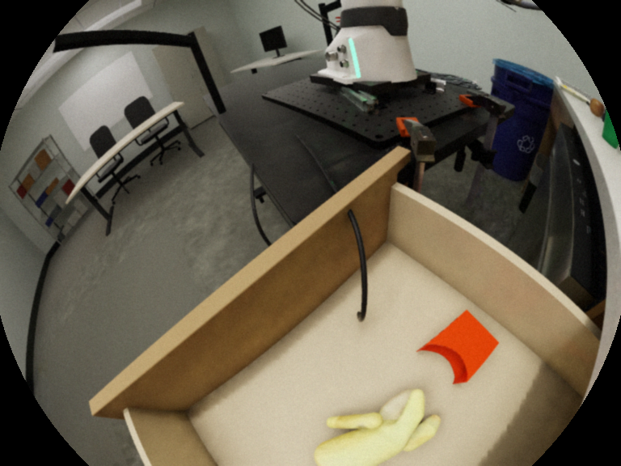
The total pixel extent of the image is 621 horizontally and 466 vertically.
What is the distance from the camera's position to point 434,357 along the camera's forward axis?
0.641 ft

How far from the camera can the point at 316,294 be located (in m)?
0.244

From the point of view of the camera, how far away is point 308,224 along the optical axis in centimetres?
18.4

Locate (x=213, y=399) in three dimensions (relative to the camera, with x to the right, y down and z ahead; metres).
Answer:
(-0.124, 0.213, 0.209)

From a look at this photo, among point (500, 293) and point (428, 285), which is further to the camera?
point (428, 285)

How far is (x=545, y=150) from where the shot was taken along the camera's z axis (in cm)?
75.7

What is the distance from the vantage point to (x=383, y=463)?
0.131 meters

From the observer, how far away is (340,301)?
10.51 inches

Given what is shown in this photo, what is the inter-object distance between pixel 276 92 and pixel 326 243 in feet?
1.644

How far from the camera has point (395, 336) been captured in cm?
22.4

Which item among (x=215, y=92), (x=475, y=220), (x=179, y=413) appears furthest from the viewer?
(x=475, y=220)

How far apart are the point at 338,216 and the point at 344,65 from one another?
0.318 m

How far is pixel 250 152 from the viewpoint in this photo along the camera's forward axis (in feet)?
1.064

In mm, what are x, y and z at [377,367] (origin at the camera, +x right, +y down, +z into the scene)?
(74, 149, 206)

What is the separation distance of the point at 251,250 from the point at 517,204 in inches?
72.04

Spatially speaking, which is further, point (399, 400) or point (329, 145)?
point (329, 145)

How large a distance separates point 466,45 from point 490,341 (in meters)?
2.279

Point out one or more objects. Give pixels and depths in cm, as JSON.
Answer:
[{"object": "toy banana", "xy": [373, 437], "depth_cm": 12.9}]
